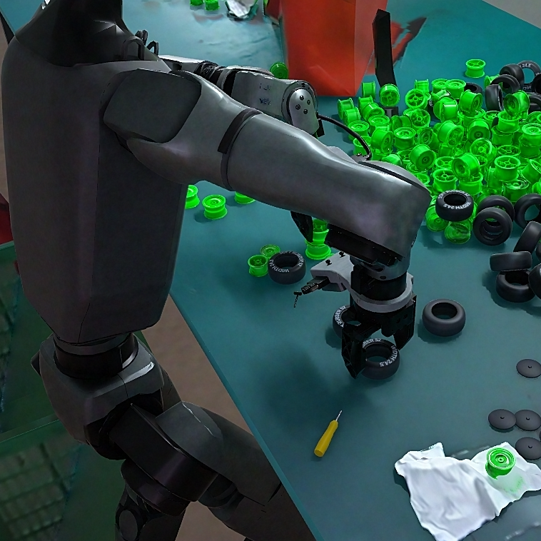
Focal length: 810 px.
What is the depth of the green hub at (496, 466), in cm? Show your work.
Physical span ~ 3.0 cm
Endpoints: (491, 477), (505, 449)
Span in pixels = sqrt((505 - 491)**2 + (477 - 449)**2) = 31 px
Depth = focal length * physical span / span in pixels = 810 * 3.0 / 31 = 78.4 cm
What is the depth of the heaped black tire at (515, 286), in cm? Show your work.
Physical span ~ 4.0 cm
Endpoints: (495, 288), (529, 285)
Span in pixels = sqrt((529 - 495)**2 + (288 - 285)**2) = 34 px
Depth = focal length * physical span / span in pixels = 810 * 4.0 / 34 = 95.3 cm
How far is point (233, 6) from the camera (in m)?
1.75
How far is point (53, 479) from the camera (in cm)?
138.5
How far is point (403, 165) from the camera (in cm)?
120.1
